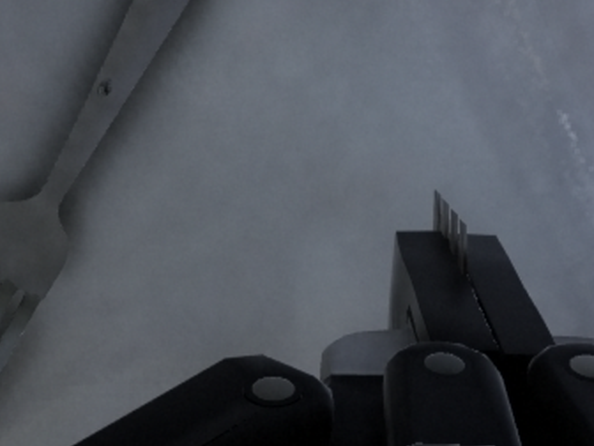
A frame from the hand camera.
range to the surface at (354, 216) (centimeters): 35.6
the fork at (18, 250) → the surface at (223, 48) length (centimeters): 8.0
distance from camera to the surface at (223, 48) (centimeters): 33.8
